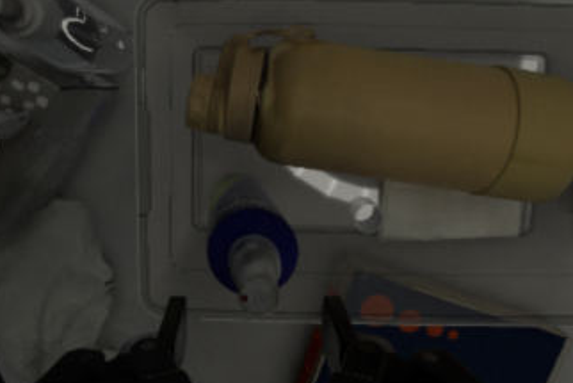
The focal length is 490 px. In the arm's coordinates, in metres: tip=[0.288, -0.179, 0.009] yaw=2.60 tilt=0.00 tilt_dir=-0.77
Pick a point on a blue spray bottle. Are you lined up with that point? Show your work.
Blue spray bottle: at (253, 214)
Where the gripper would land: (254, 299)
Offset right in the image ~ 0.000 m
Offset up in the image ~ 0.025 m
Image right, in the arm's axes = (cos(yaw), sin(yaw)) = (cos(2.60), sin(2.60)) = (-0.857, 0.516)
Image up, in the arm's axes = (-sin(yaw), cos(yaw)) = (-0.516, -0.857)
Move = offset right * image right + offset up * image up = 0.000 * (-0.857, 0.516) + 0.025 * (-0.516, -0.857) = (-0.013, -0.021) m
New position = tip + move = (0.288, -0.179) + (-0.013, -0.021) = (0.275, -0.200) m
Length of the move = sqrt((-0.013)**2 + (-0.021)**2) = 0.025 m
Lined up (within 0.02 m)? 0.025 >= 0.02, so no
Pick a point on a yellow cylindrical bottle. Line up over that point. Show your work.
Yellow cylindrical bottle: at (490, 155)
Where the gripper would land: (254, 299)
Offset right in the image ~ 0.152 m
Offset up in the image ~ 0.050 m
Image right, in the arm's axes = (cos(yaw), sin(yaw)) = (cos(2.60), sin(2.60)) = (-0.857, 0.516)
Image up, in the arm's axes = (-sin(yaw), cos(yaw)) = (-0.516, -0.857)
Move = offset right * image right + offset up * image up = 0.152 * (-0.857, 0.516) + 0.050 * (-0.516, -0.857) = (-0.156, 0.036) m
New position = tip + move = (0.288, -0.179) + (-0.156, 0.036) = (0.132, -0.143) m
Length of the move = sqrt((-0.156)**2 + 0.036**2) = 0.160 m
Lined up already (within 0.02 m)? 0.160 >= 0.02, so no
